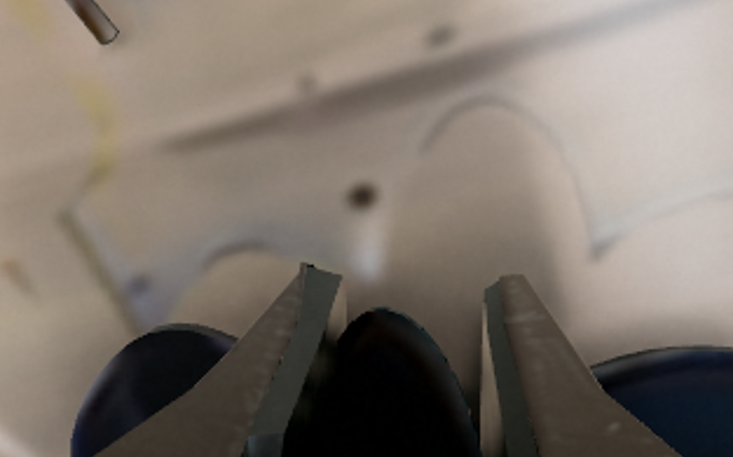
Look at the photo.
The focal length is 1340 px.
Question: Estimate depth: pixel (338, 348).
Answer: 144 mm

Question: Tell me the distance from the camera to pixel (628, 380).
Answer: 144 mm

Question: What's the z-distance of pixel (394, 329) from the camera?
Answer: 142 mm

Question: what depth is pixel (188, 427) at
Answer: 103 mm

Question: What's the camera's distance to pixel (368, 355)?
Answer: 143 mm

Question: What's the camera's distance to pixel (418, 406)?
Answer: 141 mm

Question: the depth at pixel (115, 427)?
Answer: 151 mm

